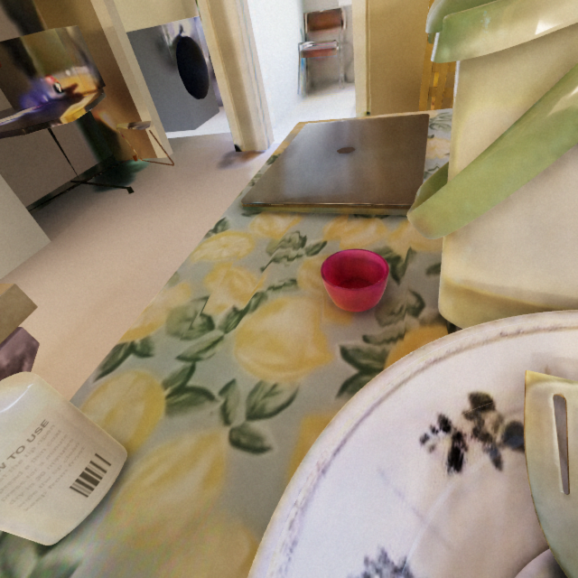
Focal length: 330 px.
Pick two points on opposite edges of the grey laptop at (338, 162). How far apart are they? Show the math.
Real span ≈ 24.1 cm
Edge pixels: (275, 160), (424, 165)
Apparent span = √((424 - 275)² + (165 - 160)²) = 149 px
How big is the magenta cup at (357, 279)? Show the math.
Real span ≈ 5.4 cm
Edge pixels: (322, 279), (387, 279)
Apparent span = 387 - 322 = 65 px
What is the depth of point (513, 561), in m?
0.152
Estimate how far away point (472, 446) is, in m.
0.177
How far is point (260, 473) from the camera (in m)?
0.209
